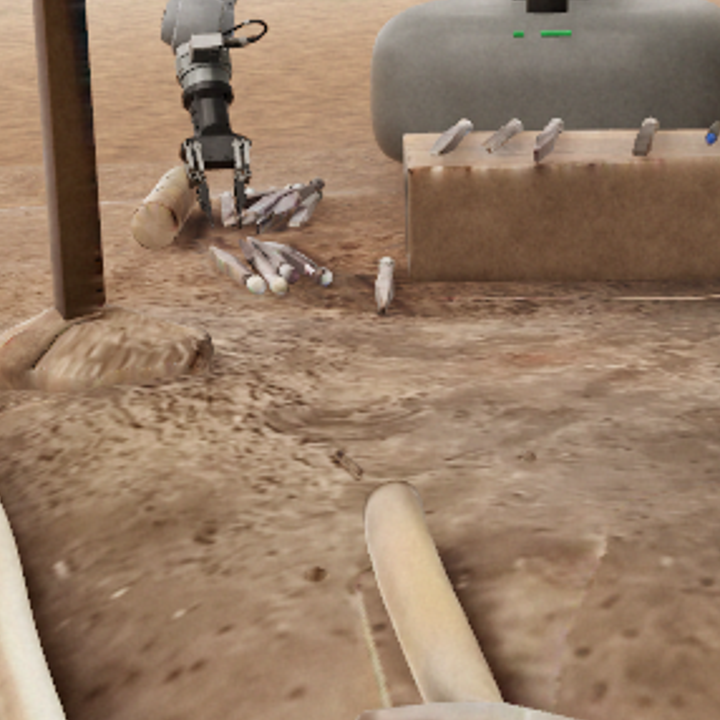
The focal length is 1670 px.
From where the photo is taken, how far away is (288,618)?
98.9cm

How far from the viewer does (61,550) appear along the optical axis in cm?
114.0

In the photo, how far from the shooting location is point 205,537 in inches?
44.86

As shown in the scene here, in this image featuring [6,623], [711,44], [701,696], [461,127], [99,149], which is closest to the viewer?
[701,696]

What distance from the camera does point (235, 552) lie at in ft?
3.634

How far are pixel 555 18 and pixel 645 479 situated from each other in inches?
50.46

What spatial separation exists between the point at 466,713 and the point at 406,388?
0.710 m

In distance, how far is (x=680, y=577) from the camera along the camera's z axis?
989mm

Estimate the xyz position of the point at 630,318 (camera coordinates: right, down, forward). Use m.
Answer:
(0.287, -0.045, 1.808)

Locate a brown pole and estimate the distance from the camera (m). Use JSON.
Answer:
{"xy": [64, 182], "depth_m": 1.467}

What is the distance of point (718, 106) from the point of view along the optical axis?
93.92 inches

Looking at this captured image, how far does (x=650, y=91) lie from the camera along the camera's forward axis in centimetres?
232.3

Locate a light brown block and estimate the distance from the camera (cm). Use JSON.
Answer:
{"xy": [701, 222], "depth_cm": 195.3}

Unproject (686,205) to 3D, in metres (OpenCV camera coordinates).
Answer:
(0.374, -0.179, 1.947)

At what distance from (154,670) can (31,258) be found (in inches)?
50.28

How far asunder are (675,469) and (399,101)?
51.00 inches

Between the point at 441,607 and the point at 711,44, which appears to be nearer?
the point at 441,607

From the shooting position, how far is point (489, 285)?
1.968 meters

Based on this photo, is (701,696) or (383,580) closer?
(701,696)
